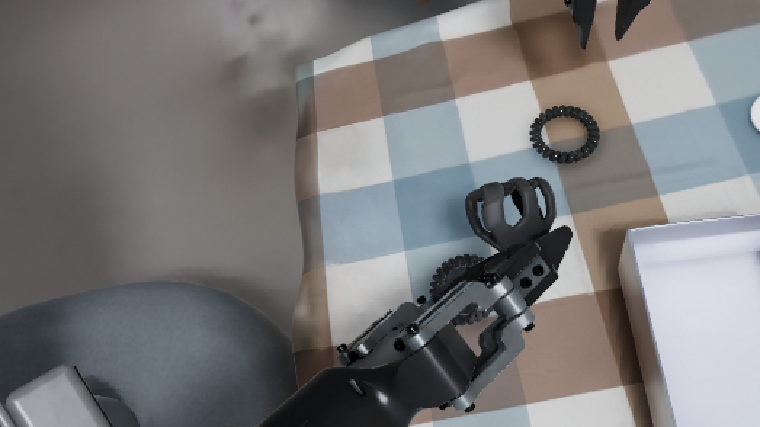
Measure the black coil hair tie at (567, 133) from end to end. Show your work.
True size ~ 5.2 cm
Edge pixels: (533, 147), (595, 122)
Apparent size = sqrt((595 - 533)**2 + (147 - 122)**2) = 67 px
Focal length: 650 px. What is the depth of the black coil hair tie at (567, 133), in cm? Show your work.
Depth = focal length * true size / apparent size = 650 * 5.2 / 67 = 50.4 cm
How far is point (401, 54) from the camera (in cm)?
58.7
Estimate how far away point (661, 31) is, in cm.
53.9
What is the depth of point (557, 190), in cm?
49.8
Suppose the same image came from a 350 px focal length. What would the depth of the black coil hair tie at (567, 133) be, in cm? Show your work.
Depth = focal length * true size / apparent size = 350 * 5.2 / 67 = 27.2 cm
